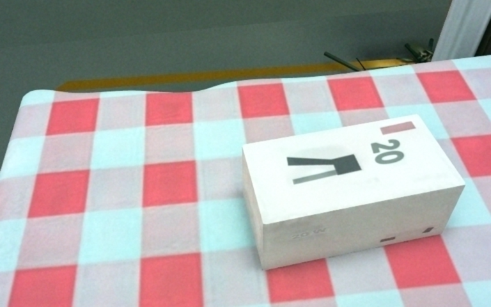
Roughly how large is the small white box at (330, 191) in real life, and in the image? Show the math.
Real span ≈ 12.8 cm
Opposite edges: (246, 209), (453, 166)
Span in the image = sqrt((453 - 246)^2 + (209 - 166)^2) = 211 px
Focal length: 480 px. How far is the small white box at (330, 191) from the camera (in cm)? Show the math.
Depth = focal length * real span / span in the image = 480 * 12.8 / 211 = 29.1 cm
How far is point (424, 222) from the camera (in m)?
0.303
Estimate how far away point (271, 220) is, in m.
0.268
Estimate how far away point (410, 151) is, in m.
0.297
